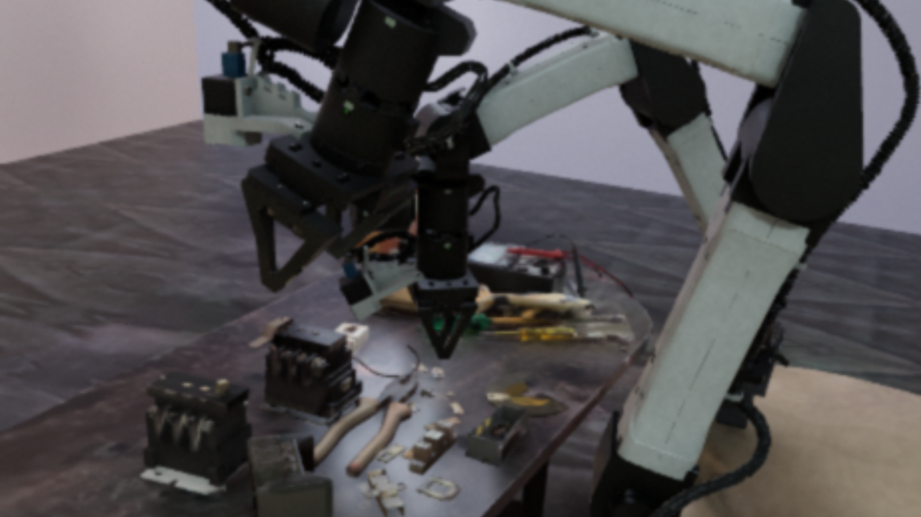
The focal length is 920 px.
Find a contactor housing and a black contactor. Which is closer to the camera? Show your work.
Contactor housing: at (288, 496), depth ≈ 74.7 cm
Black contactor: at (322, 396), depth ≈ 95.8 cm
Compare the depths: 74.7 < 95.8
Answer: contactor housing
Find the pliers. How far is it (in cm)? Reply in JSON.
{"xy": [400, 412], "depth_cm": 96.7}
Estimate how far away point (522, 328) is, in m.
1.186
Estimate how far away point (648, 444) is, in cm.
62.8
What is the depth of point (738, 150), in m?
0.593
